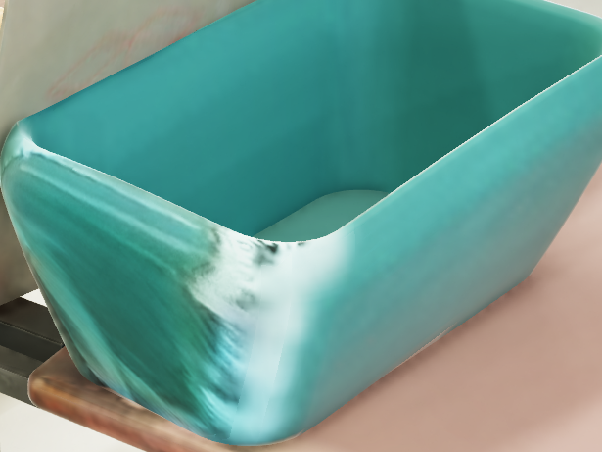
Can you tell me whether the spot at (x=128, y=354) or the spot at (x=370, y=51) is closer to the camera? Tell me briefly.

The spot at (x=128, y=354) sits closer.

Can you tell me whether the spot at (x=561, y=12) or the teal tub near (x=196, y=239) is closer to the camera? Tell me briefly.

The teal tub near (x=196, y=239) sits closer.

what is distance of the spot at (x=91, y=123) to the camera
Report lengths in meters. Tell me briefly.

I'd say 1.4 metres.

What depth does the camera see the spot at (x=291, y=373) at (meters)? Tell me briefly.

Its depth is about 1.3 metres.

What's the camera's distance to the spot at (x=502, y=224) (meters)? Tell me briefly.

The camera is 1.4 metres from the spot at (x=502, y=224).

Please tell me the depth of the spot at (x=495, y=211) as seen from the camera. Report lengths in meters. Tell me briefly.

1.4 metres, roughly.

